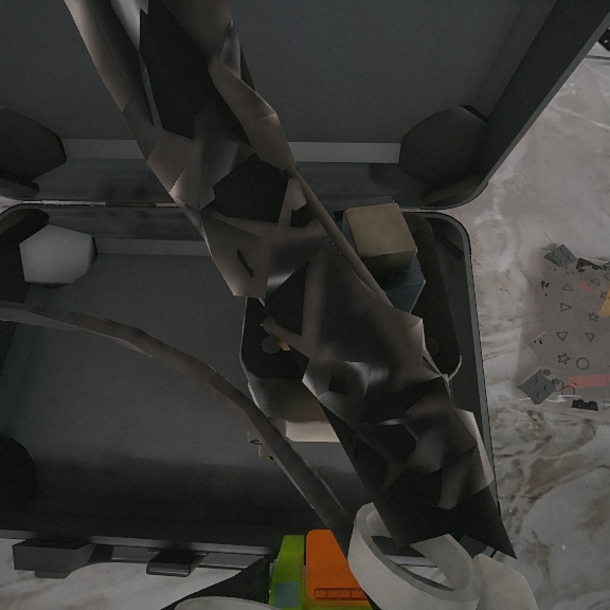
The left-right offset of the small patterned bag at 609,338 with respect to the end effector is 8.2 inches to the right.
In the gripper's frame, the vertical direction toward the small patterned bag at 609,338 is up.
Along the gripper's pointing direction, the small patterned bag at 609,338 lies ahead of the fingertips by 4.1 inches.
